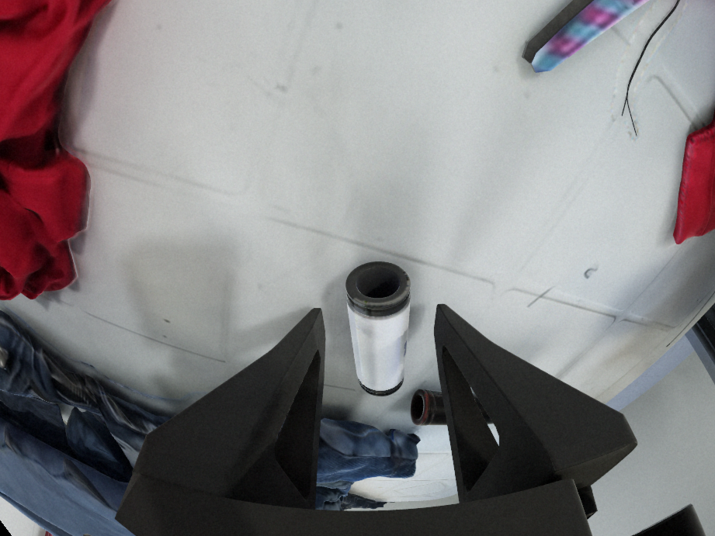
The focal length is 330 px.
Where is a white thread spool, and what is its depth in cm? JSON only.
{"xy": [377, 360], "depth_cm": 10.6}
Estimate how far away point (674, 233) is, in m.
0.10
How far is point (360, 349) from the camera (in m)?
0.11
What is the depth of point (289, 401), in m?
0.07
